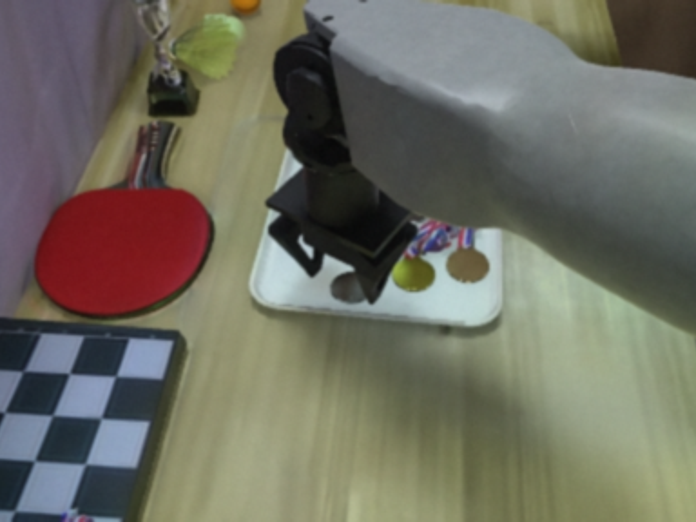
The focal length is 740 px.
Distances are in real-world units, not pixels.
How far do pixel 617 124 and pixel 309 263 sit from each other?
36.8 cm

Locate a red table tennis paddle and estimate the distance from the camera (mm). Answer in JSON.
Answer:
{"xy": [109, 265], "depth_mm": 685}

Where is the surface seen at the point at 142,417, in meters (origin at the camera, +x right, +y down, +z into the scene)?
(-0.152, 0.116, 0.545)

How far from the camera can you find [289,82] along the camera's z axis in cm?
47.1

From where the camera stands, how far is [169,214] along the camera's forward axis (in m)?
0.729

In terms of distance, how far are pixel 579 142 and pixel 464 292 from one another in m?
0.354

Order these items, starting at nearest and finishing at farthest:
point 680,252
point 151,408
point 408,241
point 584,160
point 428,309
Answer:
point 680,252, point 584,160, point 151,408, point 408,241, point 428,309

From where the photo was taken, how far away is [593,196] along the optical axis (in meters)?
0.312

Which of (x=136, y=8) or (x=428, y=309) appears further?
(x=136, y=8)

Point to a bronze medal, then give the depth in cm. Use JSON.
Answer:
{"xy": [464, 263], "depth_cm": 68.2}

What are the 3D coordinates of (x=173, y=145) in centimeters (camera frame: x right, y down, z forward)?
(-19.2, -12.6, 80.7)

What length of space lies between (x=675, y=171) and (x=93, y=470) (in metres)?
0.424

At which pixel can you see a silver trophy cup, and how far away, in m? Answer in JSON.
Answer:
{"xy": [176, 98], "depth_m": 0.844}

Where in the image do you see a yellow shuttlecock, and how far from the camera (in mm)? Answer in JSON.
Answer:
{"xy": [205, 51], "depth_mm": 933}

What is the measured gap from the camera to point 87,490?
1.665 feet

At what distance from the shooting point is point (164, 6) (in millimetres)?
767

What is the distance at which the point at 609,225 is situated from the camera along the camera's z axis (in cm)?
30.9

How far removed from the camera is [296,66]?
466 mm

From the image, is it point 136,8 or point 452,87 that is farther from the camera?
point 136,8

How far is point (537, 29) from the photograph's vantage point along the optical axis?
0.390 m

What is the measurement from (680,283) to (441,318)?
359 mm
